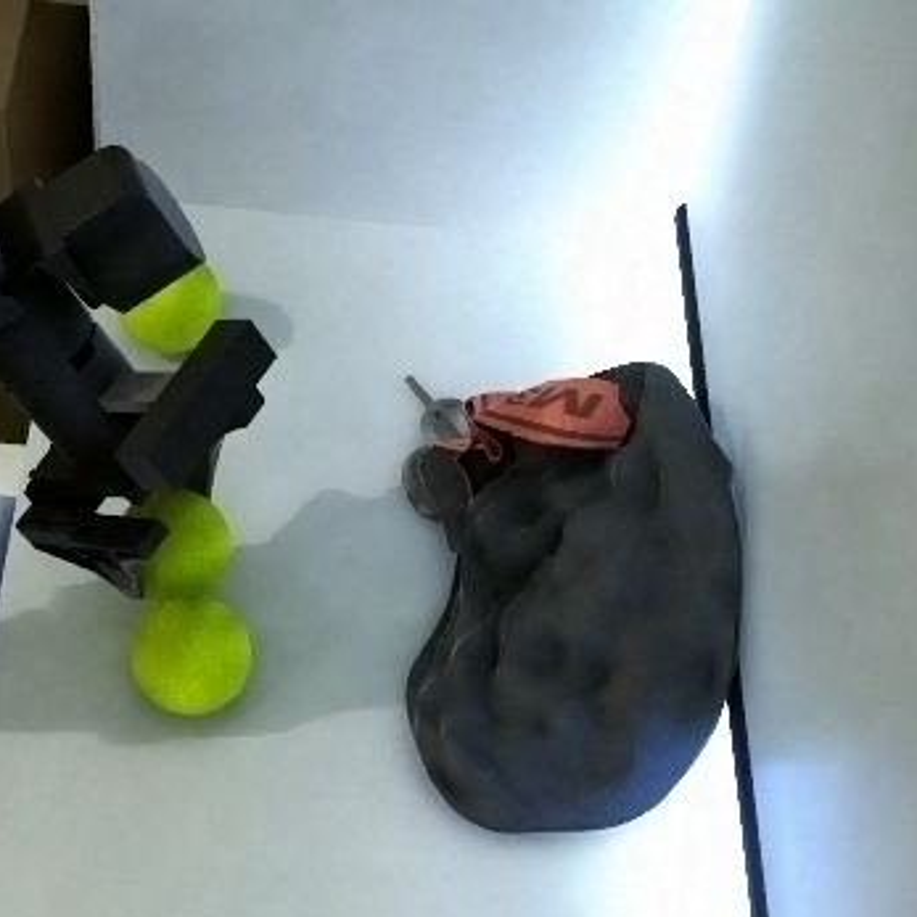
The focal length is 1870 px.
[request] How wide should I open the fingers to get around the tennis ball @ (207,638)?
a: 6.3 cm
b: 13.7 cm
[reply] a
